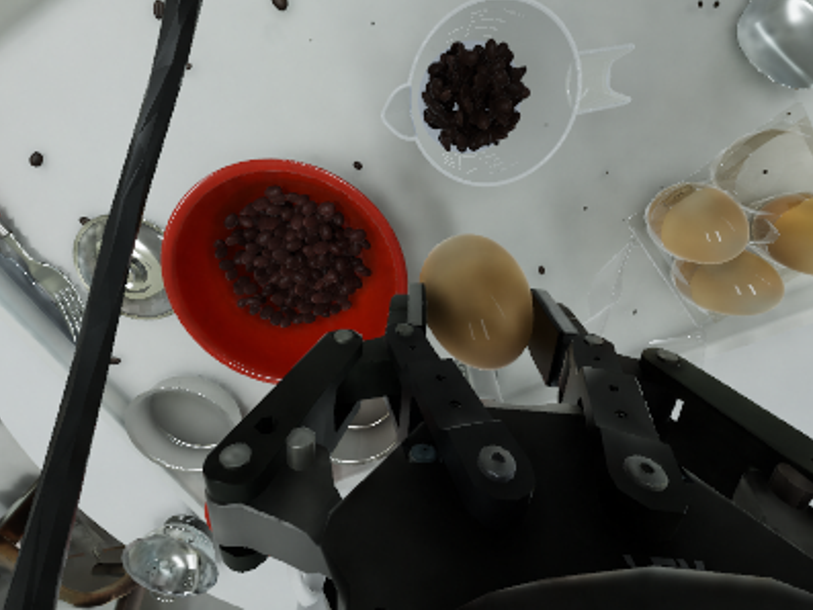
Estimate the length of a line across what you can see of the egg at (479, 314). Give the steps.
True size ≈ 5.5 cm
Edge pixels: (467, 233), (488, 370)
Size in pixels = √((488 − 467)² + (370 − 233)²) = 139 px
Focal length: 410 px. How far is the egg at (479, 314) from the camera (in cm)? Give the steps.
Distance = focal length × true size ÷ size in pixels = 410 × 5.5 ÷ 139 = 16.2 cm
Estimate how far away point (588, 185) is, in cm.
29.1
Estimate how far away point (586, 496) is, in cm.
7.6
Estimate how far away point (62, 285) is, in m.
0.335
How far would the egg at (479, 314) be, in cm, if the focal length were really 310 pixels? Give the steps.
Distance = focal length × true size ÷ size in pixels = 310 × 5.5 ÷ 139 = 12.3 cm
